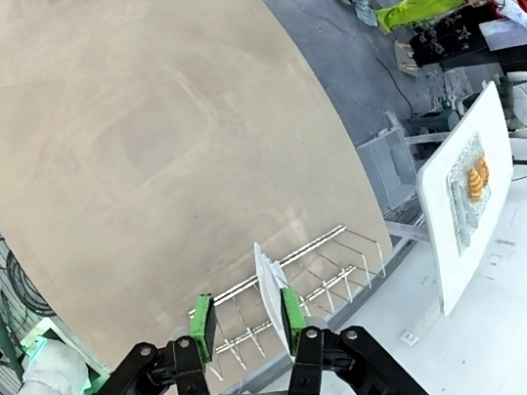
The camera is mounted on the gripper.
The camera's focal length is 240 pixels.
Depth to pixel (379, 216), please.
45.3 centimetres
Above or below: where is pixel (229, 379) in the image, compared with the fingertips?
below
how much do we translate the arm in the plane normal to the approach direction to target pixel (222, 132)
left 3.0 centimetres and up 11.1 centimetres
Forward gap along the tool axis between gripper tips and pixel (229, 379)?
15.0 centimetres
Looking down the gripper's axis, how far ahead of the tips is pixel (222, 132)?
23.9 centimetres
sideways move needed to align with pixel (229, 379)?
left 3.6 centimetres
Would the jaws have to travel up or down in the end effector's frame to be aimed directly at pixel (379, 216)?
down
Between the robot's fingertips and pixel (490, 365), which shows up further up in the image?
the robot's fingertips
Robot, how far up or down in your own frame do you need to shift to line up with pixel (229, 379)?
down 31.6 centimetres
